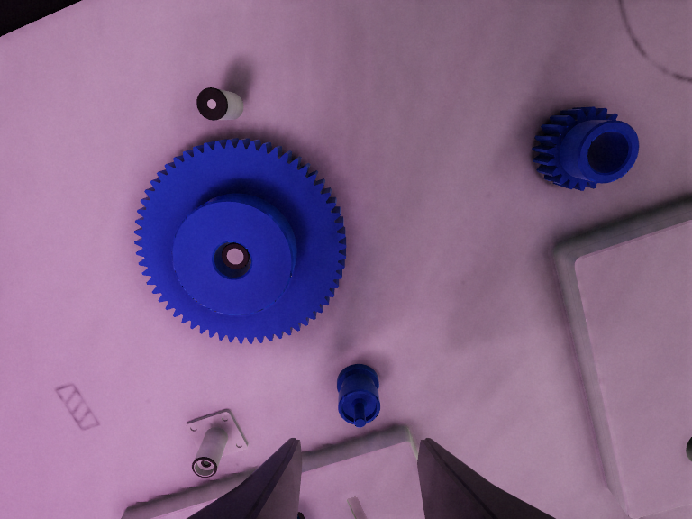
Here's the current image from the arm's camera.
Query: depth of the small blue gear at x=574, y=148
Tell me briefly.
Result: 11.3 cm.
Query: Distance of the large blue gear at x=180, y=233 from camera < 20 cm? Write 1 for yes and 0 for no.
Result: 1
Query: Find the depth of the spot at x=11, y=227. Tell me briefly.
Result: Approximately 13.7 cm.
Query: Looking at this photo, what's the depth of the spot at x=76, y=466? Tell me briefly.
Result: Roughly 16.5 cm from the viewpoint.
